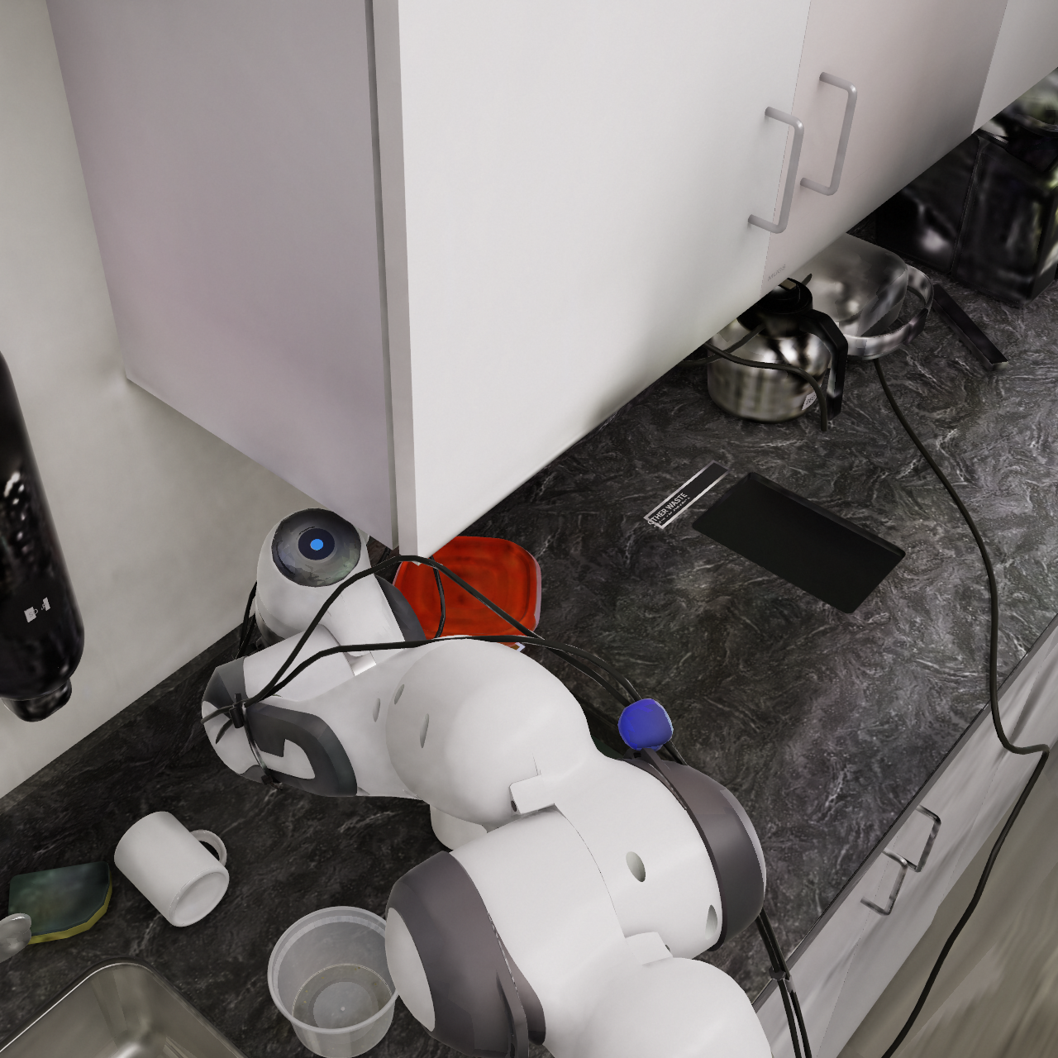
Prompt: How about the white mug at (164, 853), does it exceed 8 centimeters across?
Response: yep

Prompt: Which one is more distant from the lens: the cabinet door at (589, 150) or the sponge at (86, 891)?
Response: the sponge

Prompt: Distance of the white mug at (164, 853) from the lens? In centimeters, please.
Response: about 126 centimeters

